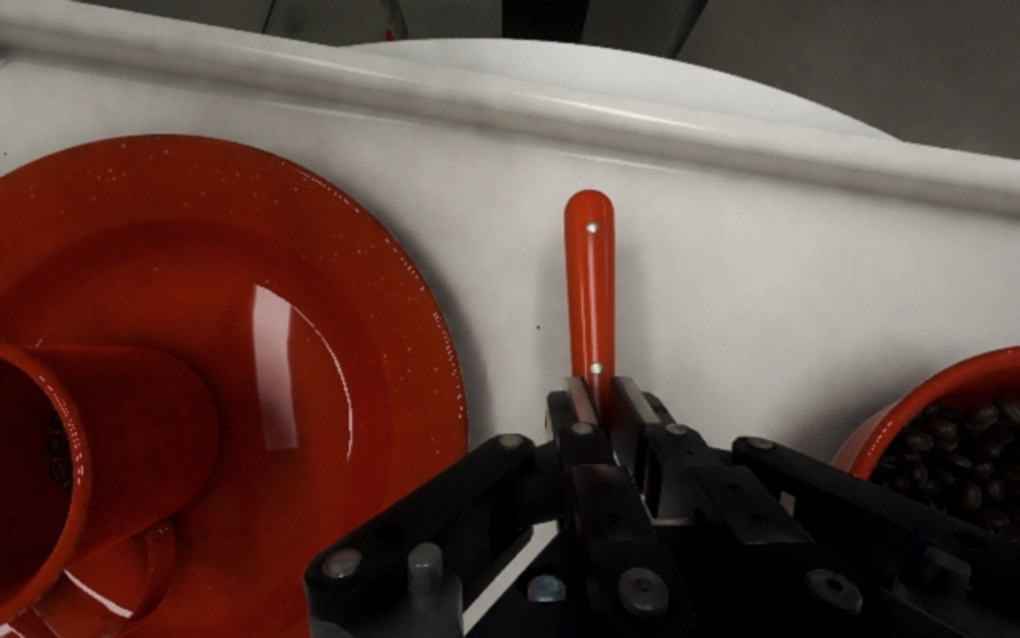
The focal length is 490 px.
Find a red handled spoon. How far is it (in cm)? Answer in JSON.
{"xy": [600, 318], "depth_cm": 16.8}
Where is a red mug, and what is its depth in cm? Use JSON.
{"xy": [101, 394], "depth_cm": 16.2}
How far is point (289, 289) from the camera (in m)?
0.225
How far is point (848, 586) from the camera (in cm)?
6.6
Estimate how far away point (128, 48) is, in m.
0.214
